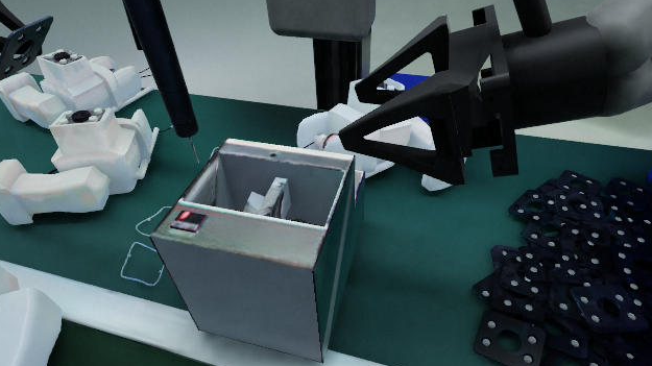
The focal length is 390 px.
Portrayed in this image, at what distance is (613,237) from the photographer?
0.437 meters

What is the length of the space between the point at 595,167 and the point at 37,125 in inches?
35.23

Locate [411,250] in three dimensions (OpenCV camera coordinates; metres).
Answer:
(0.099, 0.078, 0.449)

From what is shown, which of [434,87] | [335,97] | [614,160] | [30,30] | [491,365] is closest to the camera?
[434,87]

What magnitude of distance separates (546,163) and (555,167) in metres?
0.013

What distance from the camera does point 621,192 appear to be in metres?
0.502

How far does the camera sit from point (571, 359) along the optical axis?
349 millimetres

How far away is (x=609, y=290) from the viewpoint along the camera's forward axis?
37.8 centimetres

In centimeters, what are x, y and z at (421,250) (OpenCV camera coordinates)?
(11.1, 7.8, 44.9)

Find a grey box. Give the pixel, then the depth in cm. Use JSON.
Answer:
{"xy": [237, 200], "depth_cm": 39.9}

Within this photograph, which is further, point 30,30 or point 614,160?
point 614,160

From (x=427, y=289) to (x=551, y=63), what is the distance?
274 millimetres

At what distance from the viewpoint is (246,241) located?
10.99 inches

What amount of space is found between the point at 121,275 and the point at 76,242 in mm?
93

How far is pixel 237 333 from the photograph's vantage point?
362 mm

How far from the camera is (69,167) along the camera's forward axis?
0.495m

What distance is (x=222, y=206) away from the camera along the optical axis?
1.259 feet

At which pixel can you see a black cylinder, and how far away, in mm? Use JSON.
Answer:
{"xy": [167, 77], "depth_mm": 445}
